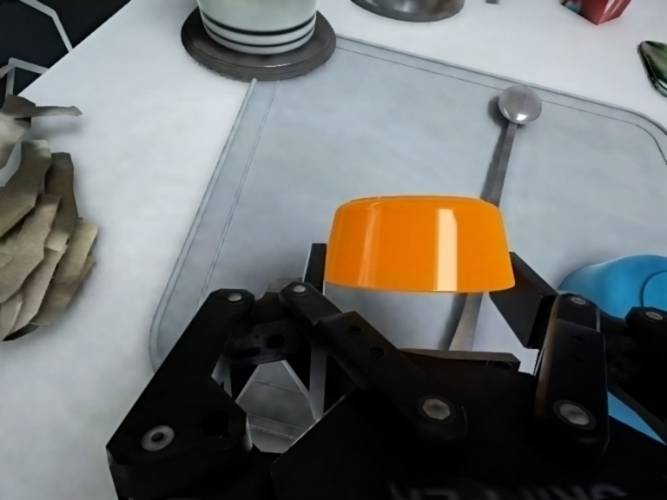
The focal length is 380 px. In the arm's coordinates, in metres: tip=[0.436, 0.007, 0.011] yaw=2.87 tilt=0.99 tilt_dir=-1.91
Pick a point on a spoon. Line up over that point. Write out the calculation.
Spoon: pixel (518, 102)
Spot straight below the gripper: (374, 318)
Gap right in the image ≈ 0.127 m
Gap up in the image ≈ 0.199 m
Image right, in the arm's axes = (cos(yaw), sin(yaw)) = (cos(2.87), sin(2.87)) = (-0.963, 0.268)
Image up, in the arm's axes = (-sin(yaw), cos(yaw)) = (-0.268, -0.963)
Move = gap right · image right + gap up · image up = 0.127 · (-0.963, 0.268) + 0.199 · (-0.268, -0.963) = (-0.176, -0.158) m
Goal = tip + move = (0.436, 0.007) + (-0.176, -0.158) = (0.260, -0.151) m
Distance to move = √((-0.176)² + (-0.158)²) = 0.237 m
Lined up to begin with (within 0.02 m)? 0.237 ≥ 0.02, so no
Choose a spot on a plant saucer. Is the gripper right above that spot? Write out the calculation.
Plant saucer: pixel (320, 55)
Spot straight below the gripper: (374, 318)
Gap right in the image ≈ -0.046 m
Gap up in the image ≈ 0.250 m
Image right, in the arm's axes = (cos(yaw), sin(yaw)) = (cos(2.87), sin(2.87)) = (-0.963, 0.268)
Image up, in the arm's axes = (-sin(yaw), cos(yaw)) = (-0.268, -0.963)
Move = gap right · image right + gap up · image up = -0.046 · (-0.963, 0.268) + 0.250 · (-0.268, -0.963) = (-0.023, -0.253) m
Goal = tip + move = (0.436, 0.007) + (-0.023, -0.253) = (0.413, -0.246) m
Distance to move = √((-0.023)² + (-0.253)²) = 0.254 m
Lined up (within 0.02 m)? 0.254 ≥ 0.02, so no
